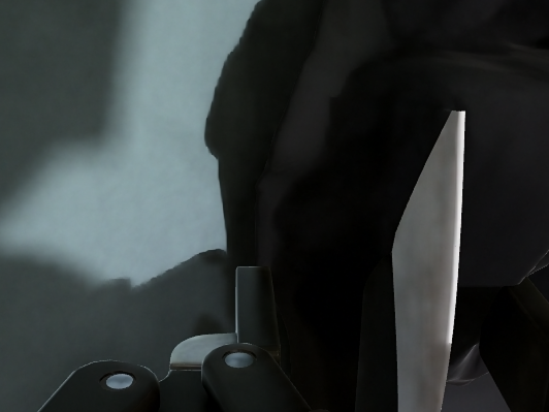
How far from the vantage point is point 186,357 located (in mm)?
132

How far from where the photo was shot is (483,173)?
0.13 metres

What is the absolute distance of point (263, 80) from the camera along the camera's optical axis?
177 millimetres

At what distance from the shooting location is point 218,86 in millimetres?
169

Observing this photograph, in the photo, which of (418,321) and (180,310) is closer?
(418,321)

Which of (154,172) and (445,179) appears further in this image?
(154,172)

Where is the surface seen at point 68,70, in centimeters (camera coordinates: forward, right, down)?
(14.6, -3.9, -2.6)

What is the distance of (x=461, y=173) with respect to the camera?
0.404ft

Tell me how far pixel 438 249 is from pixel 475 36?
0.05 m

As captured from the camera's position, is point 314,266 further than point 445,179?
Yes

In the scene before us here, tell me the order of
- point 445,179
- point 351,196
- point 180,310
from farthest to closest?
point 180,310 > point 351,196 > point 445,179

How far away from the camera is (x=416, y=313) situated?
0.14 meters

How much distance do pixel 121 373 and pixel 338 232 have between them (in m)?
0.06

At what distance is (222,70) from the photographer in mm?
169

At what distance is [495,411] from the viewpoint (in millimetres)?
229

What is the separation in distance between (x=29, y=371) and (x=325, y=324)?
6.7cm

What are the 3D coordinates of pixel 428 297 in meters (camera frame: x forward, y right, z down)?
(0.132, 0.027, 0.016)

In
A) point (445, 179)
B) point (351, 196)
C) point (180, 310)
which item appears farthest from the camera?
point (180, 310)

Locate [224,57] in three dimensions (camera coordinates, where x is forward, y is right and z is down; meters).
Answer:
(0.168, -0.011, -0.033)

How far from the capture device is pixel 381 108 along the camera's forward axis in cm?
13.9

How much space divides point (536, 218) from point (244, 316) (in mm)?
56

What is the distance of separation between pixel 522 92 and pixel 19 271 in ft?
0.32

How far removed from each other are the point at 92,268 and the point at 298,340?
0.181ft
